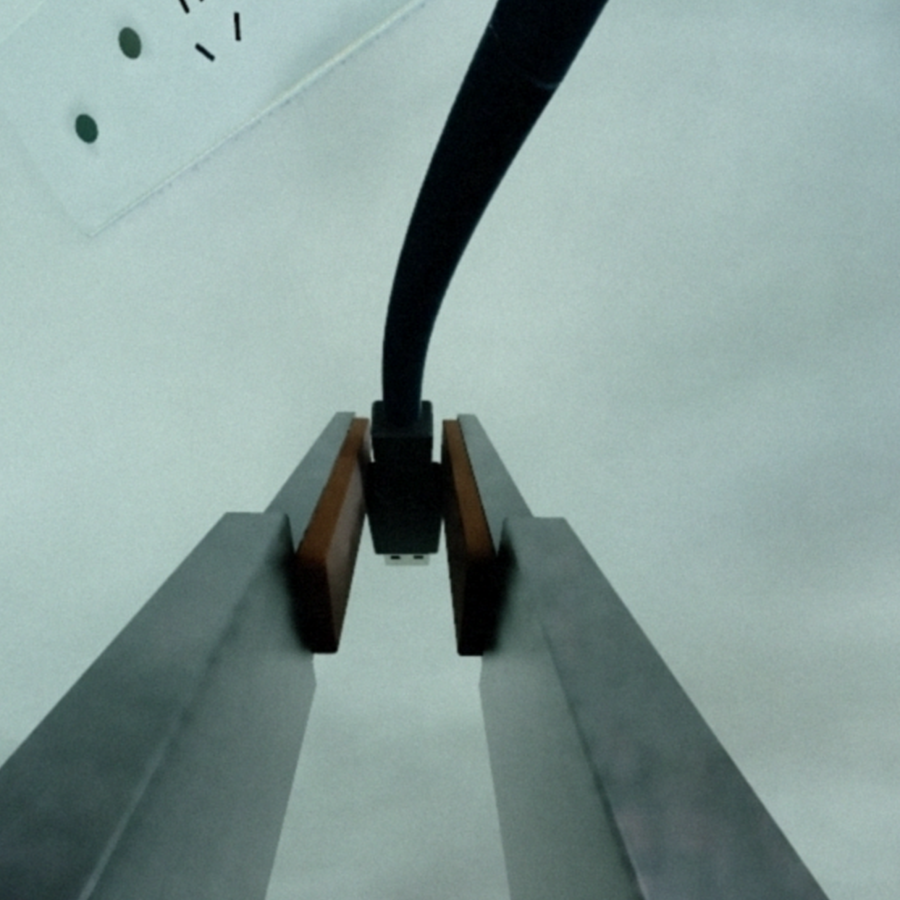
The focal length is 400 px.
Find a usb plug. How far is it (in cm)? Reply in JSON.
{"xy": [401, 450], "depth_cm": 6.3}
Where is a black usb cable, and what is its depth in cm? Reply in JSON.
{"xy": [514, 65], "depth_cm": 2.5}
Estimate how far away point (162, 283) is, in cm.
17.1
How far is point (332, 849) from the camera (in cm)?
30.6
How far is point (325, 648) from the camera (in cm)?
4.8
